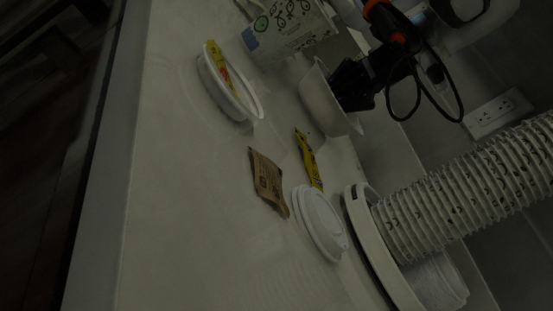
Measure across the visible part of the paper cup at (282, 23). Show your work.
Physical size ≈ 7.1 cm
Edges: (273, 3), (296, 52)
Size in pixels = √((296 − 273)² + (52 − 3)²) = 54 px
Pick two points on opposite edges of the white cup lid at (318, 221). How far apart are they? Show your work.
Physical size ≈ 8.9 cm
Edges: (300, 185), (339, 262)
Size in pixels = √((339 − 300)² + (262 − 185)²) = 86 px
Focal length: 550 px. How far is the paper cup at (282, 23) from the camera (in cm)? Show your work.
Depth = focal length × physical size / size in pixels = 550 × 7.1 / 54 = 72.3 cm
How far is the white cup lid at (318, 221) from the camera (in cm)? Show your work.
Depth = focal length × physical size / size in pixels = 550 × 8.9 / 86 = 56.9 cm
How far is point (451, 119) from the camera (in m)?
0.760
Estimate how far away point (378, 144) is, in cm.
111.4
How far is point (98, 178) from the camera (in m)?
0.336
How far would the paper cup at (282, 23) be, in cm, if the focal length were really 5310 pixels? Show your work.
Depth = focal length × physical size / size in pixels = 5310 × 7.1 / 54 = 698.2 cm
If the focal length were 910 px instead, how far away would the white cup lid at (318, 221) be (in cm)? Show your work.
Depth = focal length × physical size / size in pixels = 910 × 8.9 / 86 = 94.2 cm
